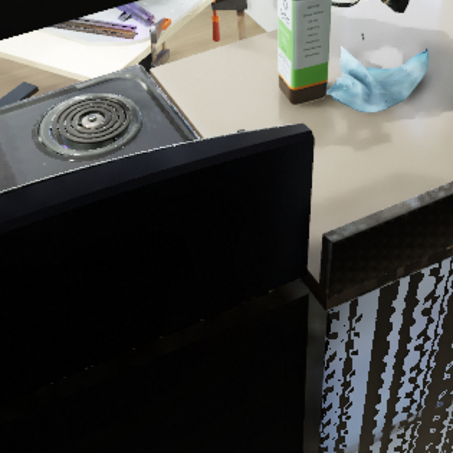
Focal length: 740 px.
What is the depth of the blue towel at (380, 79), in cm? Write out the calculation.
Real size ≈ 15.0 cm
Edges: (336, 78), (421, 80)
Size in pixels = √((421 − 336)² + (80 − 78)²) = 85 px
Distance from the camera = focal length × real size ÷ size in pixels = 740 × 15.0 ÷ 85 = 130.6 cm
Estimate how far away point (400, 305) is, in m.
1.13
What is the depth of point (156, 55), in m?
1.69
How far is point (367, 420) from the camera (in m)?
1.30
